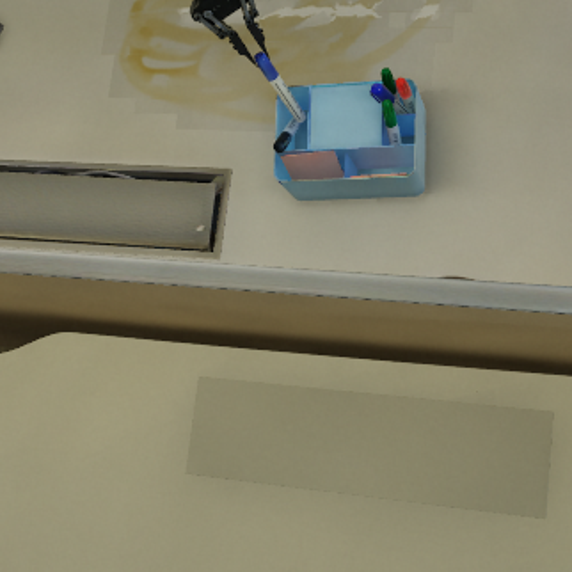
Range to the spot at [365, 453]? (in meters) 1.78
From where this photo was taken, how far away is the cable hatch lid at [91, 208]? (in meters) 1.95
the depth at the spot at [190, 139]? (in meters) 1.93
Determine whether the spot at [388, 535] is positioned at a distance of less than 3 m from the camera. (Y/N) Y
How far from the cable hatch lid at [91, 208] is the spot at [379, 130]? (in meters) 0.47
